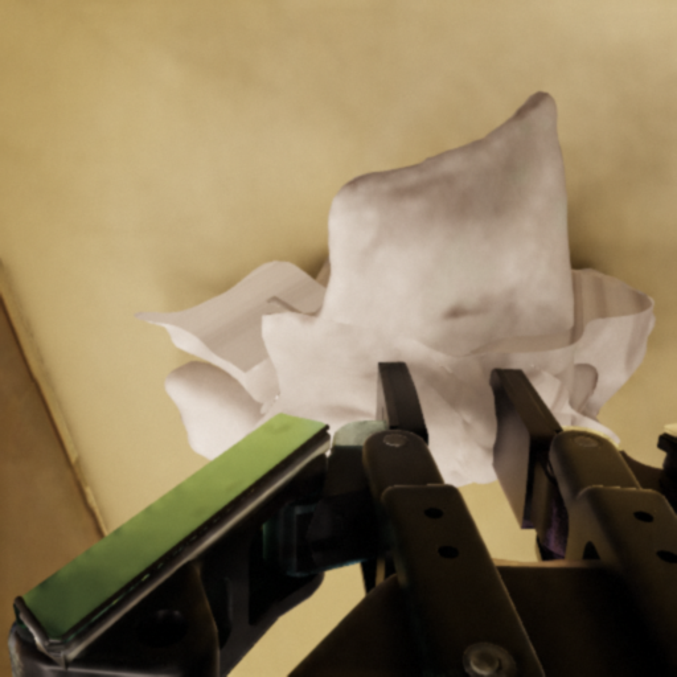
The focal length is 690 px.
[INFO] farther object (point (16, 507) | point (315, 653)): point (16, 507)
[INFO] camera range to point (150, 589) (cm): 8
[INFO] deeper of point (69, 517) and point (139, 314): point (69, 517)
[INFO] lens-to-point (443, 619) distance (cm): 8
